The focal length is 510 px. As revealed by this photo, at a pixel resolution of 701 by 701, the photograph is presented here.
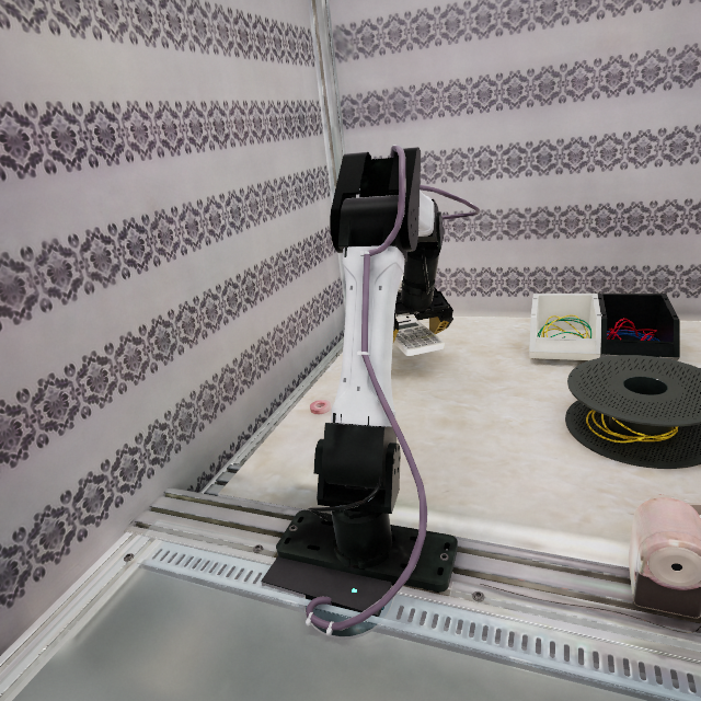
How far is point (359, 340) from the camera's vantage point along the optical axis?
0.548m

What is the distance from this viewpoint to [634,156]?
3.312ft

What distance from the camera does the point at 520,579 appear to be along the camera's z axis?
0.530 metres

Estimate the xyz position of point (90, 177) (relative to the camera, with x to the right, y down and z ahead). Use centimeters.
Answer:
(-30.2, -20.0, 59.7)

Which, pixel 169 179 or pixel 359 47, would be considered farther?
pixel 359 47

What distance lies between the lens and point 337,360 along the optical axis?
3.519ft

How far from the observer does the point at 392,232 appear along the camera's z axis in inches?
21.06

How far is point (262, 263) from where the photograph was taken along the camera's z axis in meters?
0.953

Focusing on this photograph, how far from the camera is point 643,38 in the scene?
3.055 feet

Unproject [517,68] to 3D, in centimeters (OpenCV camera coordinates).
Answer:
(33.1, -55.9, 101.7)

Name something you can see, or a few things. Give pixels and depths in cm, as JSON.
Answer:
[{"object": "wound yellow cable", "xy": [658, 437], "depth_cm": 69.1}, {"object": "white pocket calculator", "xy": [413, 330], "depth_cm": 100.6}, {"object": "dark grey spool", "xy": [656, 386], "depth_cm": 73.2}]

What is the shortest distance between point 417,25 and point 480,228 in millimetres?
433

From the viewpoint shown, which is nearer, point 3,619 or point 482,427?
point 3,619

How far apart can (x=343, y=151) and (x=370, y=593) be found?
3.175ft

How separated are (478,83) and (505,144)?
132 millimetres

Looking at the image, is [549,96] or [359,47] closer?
[549,96]

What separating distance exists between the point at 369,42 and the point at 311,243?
43.9 centimetres

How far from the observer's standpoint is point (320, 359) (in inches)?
47.52
